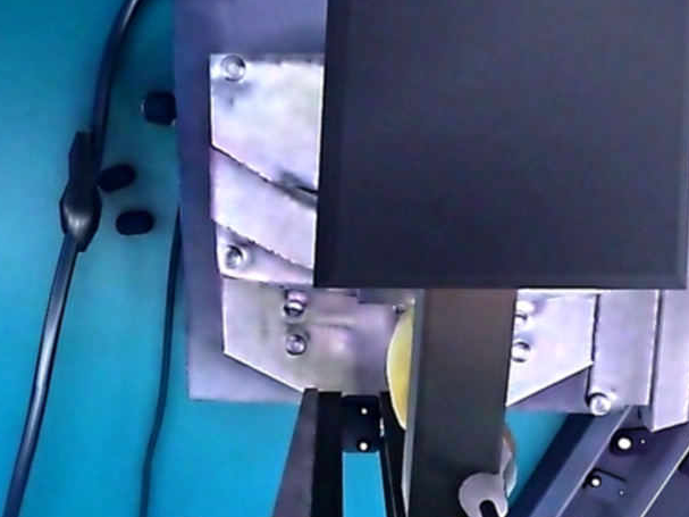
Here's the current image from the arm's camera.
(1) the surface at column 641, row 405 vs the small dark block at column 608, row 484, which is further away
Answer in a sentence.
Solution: I'd go with the small dark block at column 608, row 484.
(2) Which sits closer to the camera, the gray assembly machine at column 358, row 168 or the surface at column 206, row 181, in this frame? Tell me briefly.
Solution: The gray assembly machine at column 358, row 168, it seems.
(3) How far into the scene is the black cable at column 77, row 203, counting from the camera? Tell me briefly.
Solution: Around 26.1 cm.
